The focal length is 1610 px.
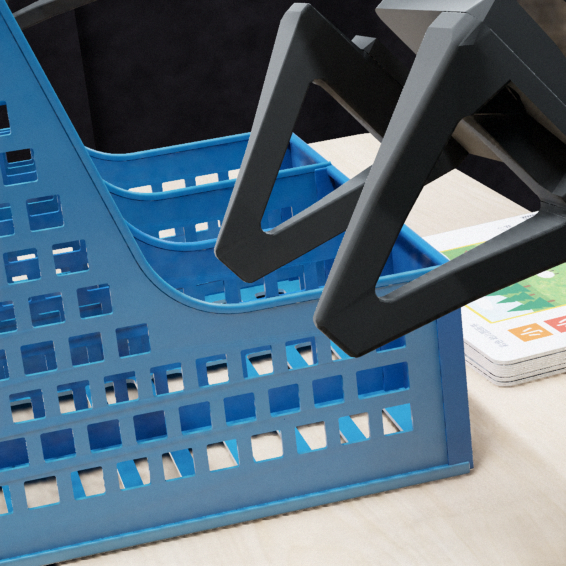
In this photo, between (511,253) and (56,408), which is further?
(56,408)

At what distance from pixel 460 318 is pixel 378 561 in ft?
0.333

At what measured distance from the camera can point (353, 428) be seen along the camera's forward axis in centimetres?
68.8

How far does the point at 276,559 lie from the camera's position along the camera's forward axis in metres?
0.602

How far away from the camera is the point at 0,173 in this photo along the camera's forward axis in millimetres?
567

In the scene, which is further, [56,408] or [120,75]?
[120,75]

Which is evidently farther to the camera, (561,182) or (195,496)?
(195,496)

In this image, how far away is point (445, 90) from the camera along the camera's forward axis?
0.362m

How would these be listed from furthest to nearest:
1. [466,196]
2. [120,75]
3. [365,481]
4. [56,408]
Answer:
[120,75] → [466,196] → [365,481] → [56,408]

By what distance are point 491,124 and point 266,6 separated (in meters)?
1.897

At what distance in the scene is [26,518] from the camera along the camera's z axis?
60.9 cm

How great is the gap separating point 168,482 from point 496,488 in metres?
0.130

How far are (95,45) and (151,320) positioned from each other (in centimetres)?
163.6

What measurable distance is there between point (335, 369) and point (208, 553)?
0.085 meters

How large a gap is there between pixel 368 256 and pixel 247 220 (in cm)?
9.6

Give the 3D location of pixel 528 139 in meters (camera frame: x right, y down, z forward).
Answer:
(0.057, -0.034, 0.376)

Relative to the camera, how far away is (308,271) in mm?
697

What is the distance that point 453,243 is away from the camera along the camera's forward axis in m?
0.876

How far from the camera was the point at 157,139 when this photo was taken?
7.397 feet

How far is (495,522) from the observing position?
0.611 meters

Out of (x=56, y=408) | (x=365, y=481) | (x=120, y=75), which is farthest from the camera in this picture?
(x=120, y=75)

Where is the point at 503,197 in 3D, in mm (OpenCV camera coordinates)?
(136, -53, 995)

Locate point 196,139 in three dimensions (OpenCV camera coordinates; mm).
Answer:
(-122, -202, 2273)
